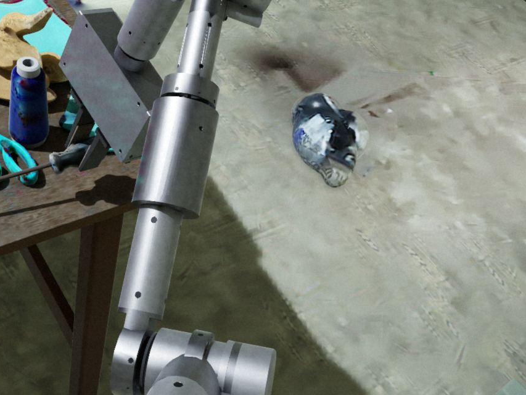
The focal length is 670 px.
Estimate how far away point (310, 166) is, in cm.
213.9
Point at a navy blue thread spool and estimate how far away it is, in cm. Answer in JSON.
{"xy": [31, 75], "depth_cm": 81.7}
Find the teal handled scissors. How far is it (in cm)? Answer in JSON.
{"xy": [6, 142], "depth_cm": 86.8}
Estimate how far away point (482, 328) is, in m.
1.861
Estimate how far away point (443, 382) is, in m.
1.723
